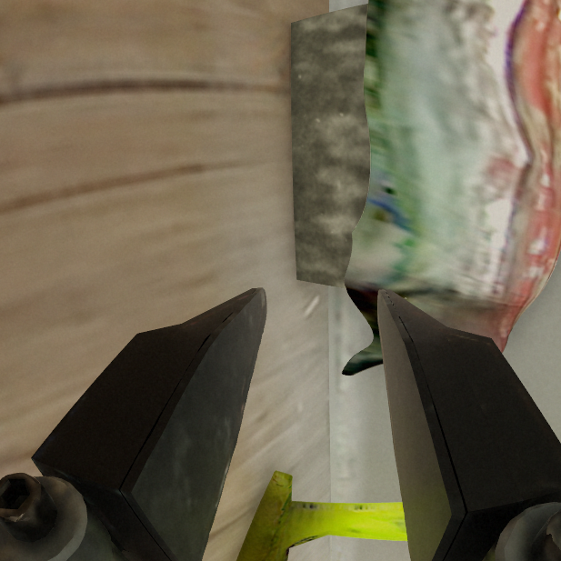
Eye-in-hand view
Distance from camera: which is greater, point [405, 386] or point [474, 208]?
Point [474, 208]

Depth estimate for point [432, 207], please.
~4 inches

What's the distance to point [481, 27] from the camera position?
~3 inches

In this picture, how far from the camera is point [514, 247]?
~4 inches

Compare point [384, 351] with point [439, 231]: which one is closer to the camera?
Point [384, 351]

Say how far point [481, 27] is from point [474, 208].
~2 inches

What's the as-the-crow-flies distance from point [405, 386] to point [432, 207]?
~3 inches

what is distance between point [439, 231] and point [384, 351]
~2 inches

